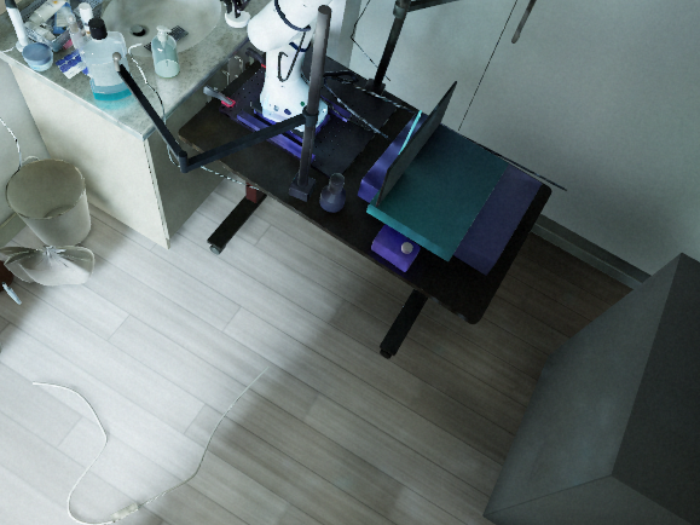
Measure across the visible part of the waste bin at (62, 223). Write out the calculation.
Actual size ~ 26.1 cm
Edges: (28, 226), (82, 174)
Apparent size = sqrt((82 - 28)**2 + (226 - 174)**2) = 75 px
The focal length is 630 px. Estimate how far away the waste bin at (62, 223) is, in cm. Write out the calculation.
Distance from the camera = focal length * actual size / apparent size = 630 * 26.1 / 75 = 219.2 cm
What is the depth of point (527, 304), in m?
2.712
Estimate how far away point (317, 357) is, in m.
2.434
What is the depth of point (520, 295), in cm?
272.6
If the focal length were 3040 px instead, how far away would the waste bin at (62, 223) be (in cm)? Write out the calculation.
Distance from the camera = focal length * actual size / apparent size = 3040 * 26.1 / 75 = 1057.9 cm
